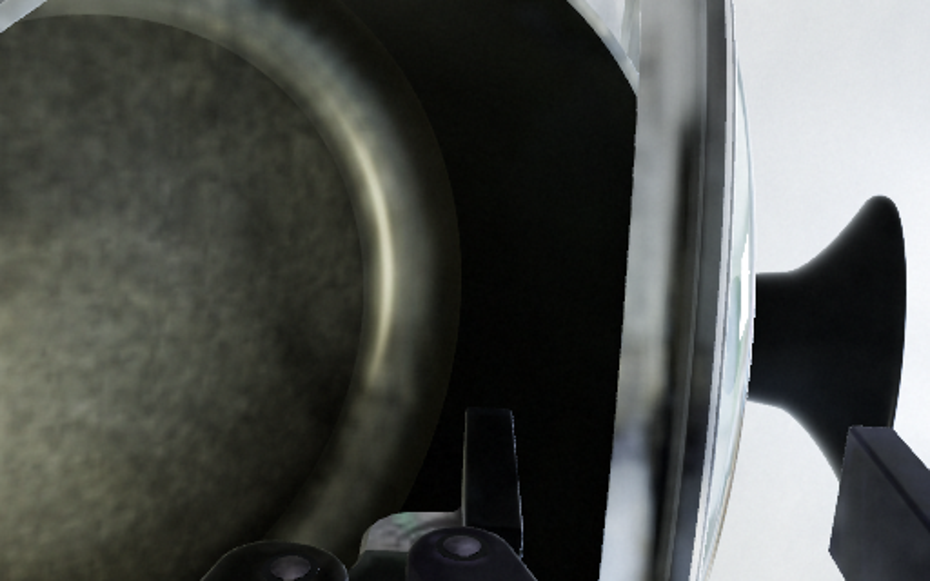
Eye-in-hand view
Operator: For alignment with the spot at pixel 525,529, would you move the gripper left or right?
Robot: left
Operator: What left/right and up/down correction puts the spot at pixel 215,133 dead ahead of the jaws? Spell it out.
Robot: eighty-one millimetres to the left; forty-two millimetres up
Operator: How far to go forward till I'm level with the spot at pixel 429,440? Spell it out.
Robot: seventy-eight millimetres
